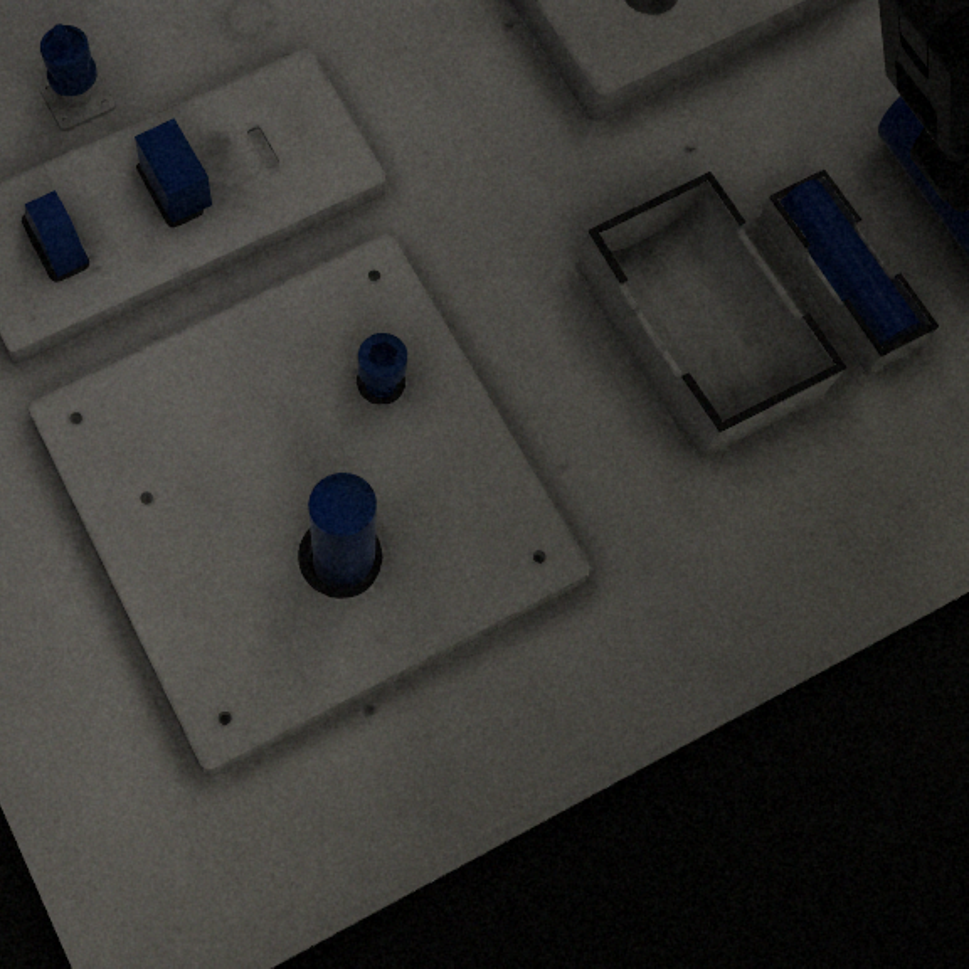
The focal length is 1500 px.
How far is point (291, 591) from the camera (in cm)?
38.4
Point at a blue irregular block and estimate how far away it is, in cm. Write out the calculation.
Pixel: (189, 180)
Edge pixels: (150, 129), (196, 211)
Apparent size = √((196 − 150)² + (211 − 129)²) = 94 px
Real size ≈ 2.5 cm
Depth = focal length × real size / apparent size = 1500 × 2.5 / 94 = 39.9 cm
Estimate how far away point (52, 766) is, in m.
0.379
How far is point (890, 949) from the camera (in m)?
0.366
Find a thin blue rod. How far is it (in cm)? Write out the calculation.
Pixel: (810, 217)
Edge pixels: (827, 279), (868, 250)
Apparent size = √((868 − 827)² + (279 − 250)²) = 50 px
Real size ≈ 1.3 cm
Depth = focal length × real size / apparent size = 1500 × 1.3 / 50 = 39.0 cm
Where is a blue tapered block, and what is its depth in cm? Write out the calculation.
Pixel: (52, 211)
Edge pixels: (38, 198), (73, 269)
Apparent size = √((73 − 38)² + (269 − 198)²) = 79 px
Real size ≈ 2.2 cm
Depth = focal length × real size / apparent size = 1500 × 2.2 / 79 = 41.8 cm
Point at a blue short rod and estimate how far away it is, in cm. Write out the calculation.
Pixel: (337, 522)
Edge pixels: (311, 530), (375, 530)
Apparent size = 375 − 311 = 64 px
Real size ≈ 1.5 cm
Depth = focal length × real size / apparent size = 1500 × 1.5 / 64 = 35.2 cm
